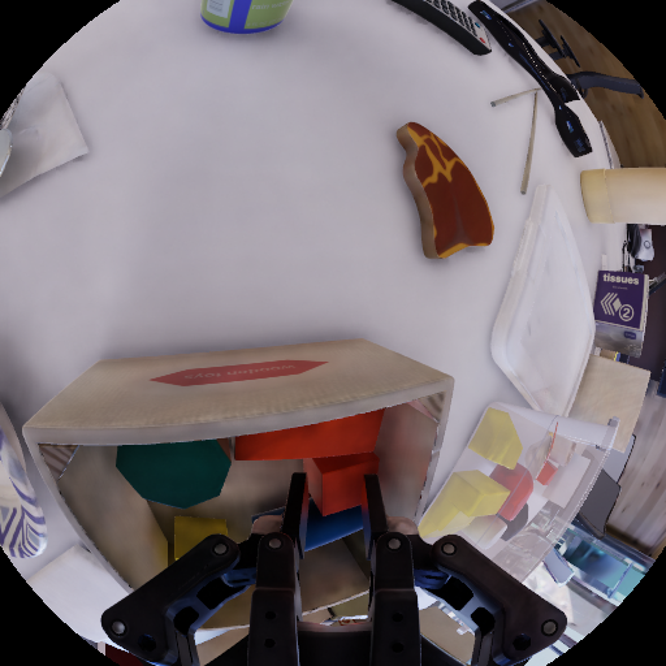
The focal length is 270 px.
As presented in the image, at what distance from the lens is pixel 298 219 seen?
115 mm

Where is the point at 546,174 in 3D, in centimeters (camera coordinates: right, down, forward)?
(24.2, -17.9, 20.3)

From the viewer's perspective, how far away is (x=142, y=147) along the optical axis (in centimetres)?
7.8

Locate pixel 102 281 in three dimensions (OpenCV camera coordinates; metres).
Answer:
(-0.097, -0.022, 0.084)

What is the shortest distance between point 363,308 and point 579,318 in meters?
0.363

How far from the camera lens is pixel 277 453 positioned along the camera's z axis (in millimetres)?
93

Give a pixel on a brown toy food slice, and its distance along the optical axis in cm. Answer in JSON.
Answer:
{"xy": [442, 223], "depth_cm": 13.4}

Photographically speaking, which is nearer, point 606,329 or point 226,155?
point 226,155

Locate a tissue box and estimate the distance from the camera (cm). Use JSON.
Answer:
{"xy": [615, 301], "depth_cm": 28.7}

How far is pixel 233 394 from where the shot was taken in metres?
0.069

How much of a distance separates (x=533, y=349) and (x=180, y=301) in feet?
0.921

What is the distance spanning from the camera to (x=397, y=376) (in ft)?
0.277

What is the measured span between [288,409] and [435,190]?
135mm

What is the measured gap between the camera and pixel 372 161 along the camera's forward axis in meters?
0.123

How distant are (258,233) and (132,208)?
0.191ft

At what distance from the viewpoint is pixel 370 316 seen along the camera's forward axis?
0.456 ft

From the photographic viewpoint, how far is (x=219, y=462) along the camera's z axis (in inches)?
2.94

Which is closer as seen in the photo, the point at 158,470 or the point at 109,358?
the point at 158,470

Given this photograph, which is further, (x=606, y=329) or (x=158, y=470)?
(x=606, y=329)

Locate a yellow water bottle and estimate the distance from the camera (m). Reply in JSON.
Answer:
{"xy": [606, 200], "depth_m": 0.226}

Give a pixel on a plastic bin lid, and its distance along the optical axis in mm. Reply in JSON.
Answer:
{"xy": [533, 347], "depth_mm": 211}
